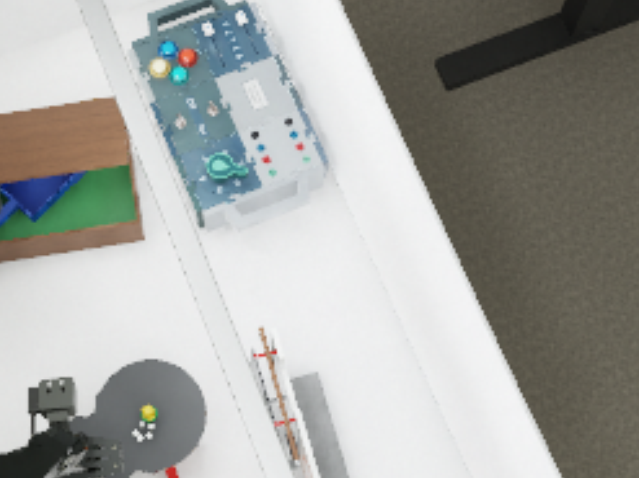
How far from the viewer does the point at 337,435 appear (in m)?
2.197

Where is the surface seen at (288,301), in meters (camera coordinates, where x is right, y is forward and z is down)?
(-0.049, 2.260, 0.097)

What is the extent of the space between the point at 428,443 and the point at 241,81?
2.080 ft

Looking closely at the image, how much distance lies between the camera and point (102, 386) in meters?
2.209

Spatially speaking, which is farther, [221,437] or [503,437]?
[221,437]

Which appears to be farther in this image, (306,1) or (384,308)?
(384,308)

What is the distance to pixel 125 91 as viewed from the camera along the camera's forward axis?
1806 millimetres

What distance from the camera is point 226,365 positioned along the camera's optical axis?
66.96 inches

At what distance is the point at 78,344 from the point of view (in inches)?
87.72

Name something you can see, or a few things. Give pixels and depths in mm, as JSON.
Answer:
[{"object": "control box", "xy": [236, 135], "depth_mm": 2257}]

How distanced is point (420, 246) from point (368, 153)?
0.570 feet

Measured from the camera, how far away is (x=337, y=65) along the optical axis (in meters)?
2.033

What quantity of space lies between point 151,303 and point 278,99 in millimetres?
379

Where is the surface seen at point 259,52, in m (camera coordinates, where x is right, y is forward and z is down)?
(-0.095, 2.302, -0.297)

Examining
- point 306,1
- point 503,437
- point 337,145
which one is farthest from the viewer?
point 337,145

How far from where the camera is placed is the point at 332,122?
7.216 feet

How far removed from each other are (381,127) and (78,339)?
2.071ft

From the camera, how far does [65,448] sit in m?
1.786
